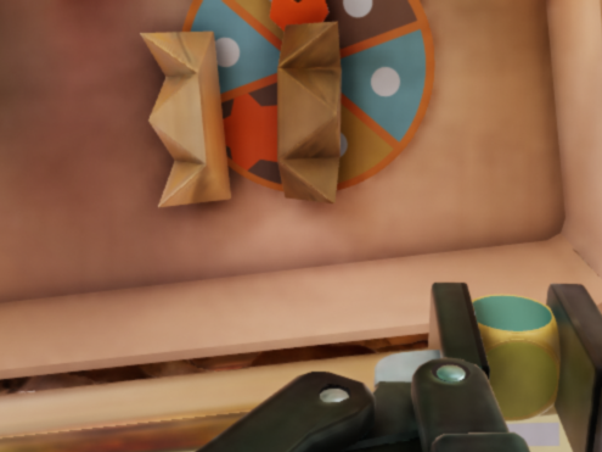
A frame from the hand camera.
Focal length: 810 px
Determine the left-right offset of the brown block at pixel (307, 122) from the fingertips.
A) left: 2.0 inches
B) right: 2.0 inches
A
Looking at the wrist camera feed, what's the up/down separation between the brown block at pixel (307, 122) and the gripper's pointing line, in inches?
Up: 0.6 inches.
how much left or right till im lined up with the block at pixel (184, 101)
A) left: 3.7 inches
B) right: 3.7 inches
A
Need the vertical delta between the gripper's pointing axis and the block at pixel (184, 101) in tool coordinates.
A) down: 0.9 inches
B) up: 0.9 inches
B
